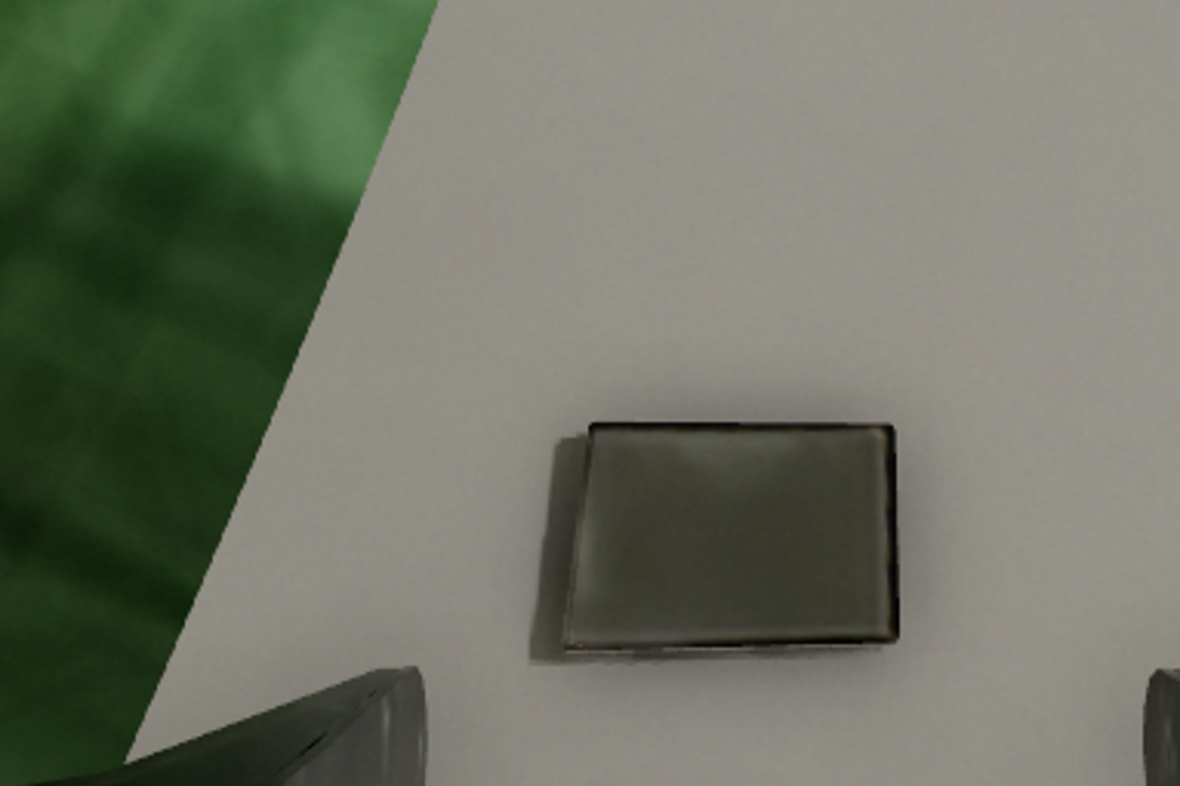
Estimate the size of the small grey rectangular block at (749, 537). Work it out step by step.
Actual size ≈ 2.2 cm
Opposite edges: (576, 537), (895, 537)
Size in the image = 895 − 576 = 319 px
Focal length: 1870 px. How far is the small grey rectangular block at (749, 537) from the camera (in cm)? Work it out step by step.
Depth = focal length × actual size ÷ size in the image = 1870 × 2.2 ÷ 319 = 12.9 cm
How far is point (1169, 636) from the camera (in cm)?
13.2
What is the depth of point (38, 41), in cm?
42.8
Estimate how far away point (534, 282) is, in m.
0.14
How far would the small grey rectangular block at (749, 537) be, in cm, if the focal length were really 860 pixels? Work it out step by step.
Depth = focal length × actual size ÷ size in the image = 860 × 2.2 ÷ 319 = 5.9 cm
